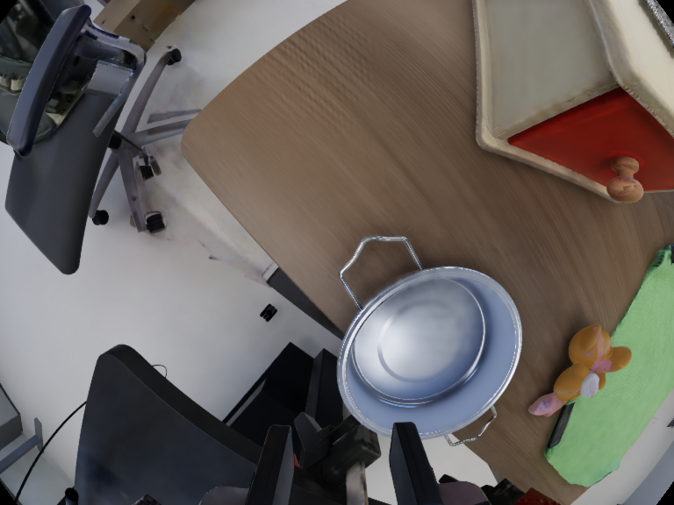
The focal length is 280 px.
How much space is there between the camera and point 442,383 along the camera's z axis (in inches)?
6.06

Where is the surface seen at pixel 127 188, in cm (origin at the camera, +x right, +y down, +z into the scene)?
(-68.3, -20.8, 72.3)

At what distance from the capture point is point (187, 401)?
13.4cm

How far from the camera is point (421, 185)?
0.470 feet

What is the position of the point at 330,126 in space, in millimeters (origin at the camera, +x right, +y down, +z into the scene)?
(-4, -67, 140)

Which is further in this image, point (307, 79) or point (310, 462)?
point (310, 462)

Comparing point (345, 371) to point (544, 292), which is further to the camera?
point (544, 292)

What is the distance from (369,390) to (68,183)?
2.190 feet

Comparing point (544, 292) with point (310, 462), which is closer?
point (544, 292)

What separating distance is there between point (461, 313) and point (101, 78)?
1.891ft

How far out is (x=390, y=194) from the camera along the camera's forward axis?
0.144m

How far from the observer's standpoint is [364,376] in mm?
153

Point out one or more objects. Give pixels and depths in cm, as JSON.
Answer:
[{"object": "silver pot", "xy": [414, 364], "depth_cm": 15.2}, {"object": "orange plush toy", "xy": [584, 352], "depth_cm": 13.2}]

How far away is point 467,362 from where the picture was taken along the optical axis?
152 mm

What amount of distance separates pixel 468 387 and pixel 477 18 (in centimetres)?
24.0

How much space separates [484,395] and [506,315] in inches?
1.98

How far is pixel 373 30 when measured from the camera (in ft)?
0.437

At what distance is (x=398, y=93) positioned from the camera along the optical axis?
0.138 metres
